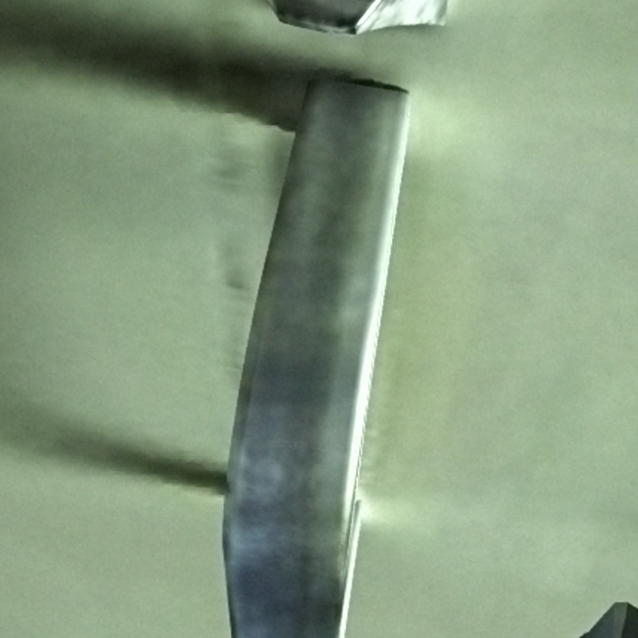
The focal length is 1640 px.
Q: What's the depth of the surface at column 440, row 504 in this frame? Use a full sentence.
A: Seen from the camera, the surface at column 440, row 504 lies at a depth of 0.195 m.
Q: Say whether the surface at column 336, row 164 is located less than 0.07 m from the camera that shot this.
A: No
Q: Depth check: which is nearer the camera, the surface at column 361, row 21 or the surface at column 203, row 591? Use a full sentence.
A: Of the surface at column 361, row 21 and the surface at column 203, row 591, the camera is closer to the surface at column 361, row 21.
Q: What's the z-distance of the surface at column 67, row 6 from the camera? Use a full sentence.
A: From the lens, the surface at column 67, row 6 is about 0.119 m away.
